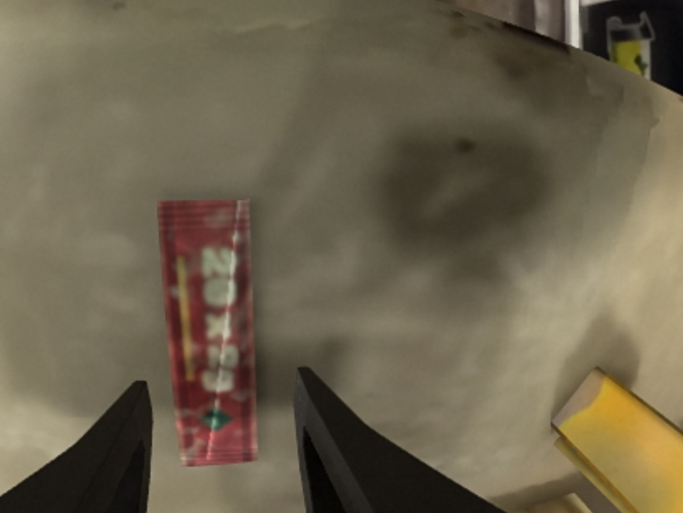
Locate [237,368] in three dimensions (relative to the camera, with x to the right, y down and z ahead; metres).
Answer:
(-0.029, 0.032, 0.126)

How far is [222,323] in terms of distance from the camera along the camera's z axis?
12.1cm

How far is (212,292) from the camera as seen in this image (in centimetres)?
11.8

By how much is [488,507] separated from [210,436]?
0.10 metres

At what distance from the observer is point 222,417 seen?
0.13m

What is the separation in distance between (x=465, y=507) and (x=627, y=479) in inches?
4.87

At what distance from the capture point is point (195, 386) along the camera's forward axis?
12.5 centimetres

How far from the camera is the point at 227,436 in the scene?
134 mm

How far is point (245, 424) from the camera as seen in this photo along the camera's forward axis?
0.439ft

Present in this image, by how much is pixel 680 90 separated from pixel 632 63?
0.10 metres

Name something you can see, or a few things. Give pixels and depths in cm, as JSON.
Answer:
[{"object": "yellow drink carton", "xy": [644, 479], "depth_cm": 12.5}, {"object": "red coffee stick packet", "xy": [191, 270], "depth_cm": 11.5}]

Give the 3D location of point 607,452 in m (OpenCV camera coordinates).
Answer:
(0.103, 0.073, 0.144)

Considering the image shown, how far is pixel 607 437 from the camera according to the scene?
0.15 m

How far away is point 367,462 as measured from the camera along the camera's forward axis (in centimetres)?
6.7
